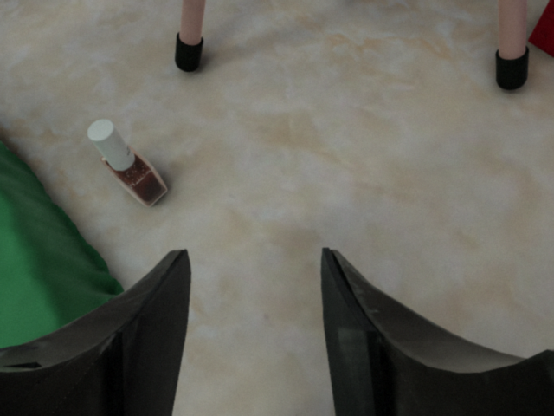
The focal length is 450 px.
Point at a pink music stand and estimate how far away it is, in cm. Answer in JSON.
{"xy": [513, 26], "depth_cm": 27.3}
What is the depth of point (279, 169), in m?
0.305
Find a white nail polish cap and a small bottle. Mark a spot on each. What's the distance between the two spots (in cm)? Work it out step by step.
White nail polish cap: pixel (115, 149), depth: about 26.0 cm
Small bottle: pixel (135, 177), depth: about 27.6 cm
Difference in the image plane: about 1.6 cm
Depth difference = 27.6 - 26.0 = 1.6 cm
Total distance = sqrt(difference in the image plane^2 + depth difference^2) = sqrt(1.6^2 + 1.6^2) = 2.3 cm
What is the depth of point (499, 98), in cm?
31.3
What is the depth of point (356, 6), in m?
0.364
